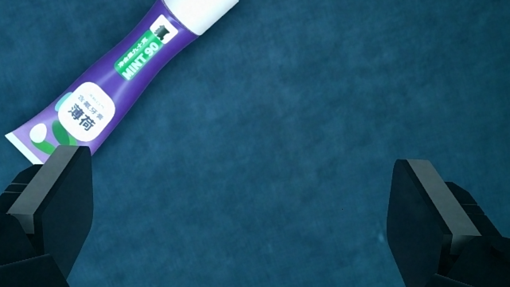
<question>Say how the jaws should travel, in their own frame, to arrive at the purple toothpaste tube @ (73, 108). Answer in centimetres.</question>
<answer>Shift 10.0 cm left, 5.4 cm down and 21.2 cm forward.</answer>
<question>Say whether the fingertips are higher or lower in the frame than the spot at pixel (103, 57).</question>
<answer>The fingertips are lower in the frame.</answer>
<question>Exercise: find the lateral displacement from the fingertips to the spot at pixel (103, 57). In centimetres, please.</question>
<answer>8.2 cm left or so.</answer>
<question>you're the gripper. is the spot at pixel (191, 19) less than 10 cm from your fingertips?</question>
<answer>No</answer>
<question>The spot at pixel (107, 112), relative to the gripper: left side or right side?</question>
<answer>Should be left.</answer>
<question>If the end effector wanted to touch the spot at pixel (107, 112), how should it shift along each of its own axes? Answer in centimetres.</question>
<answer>Measured from the fingertips in the gripper's frame, the spot at pixel (107, 112) lies 7.9 cm left, 5.5 cm down and 21.1 cm forward.</answer>
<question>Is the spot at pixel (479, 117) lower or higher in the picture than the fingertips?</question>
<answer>In the picture, the spot at pixel (479, 117) appears higher than the fingertips.</answer>
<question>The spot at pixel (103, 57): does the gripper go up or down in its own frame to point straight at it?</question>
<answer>In the gripper frame, pointing straight at the spot at pixel (103, 57) requires the gripper to move down.</answer>
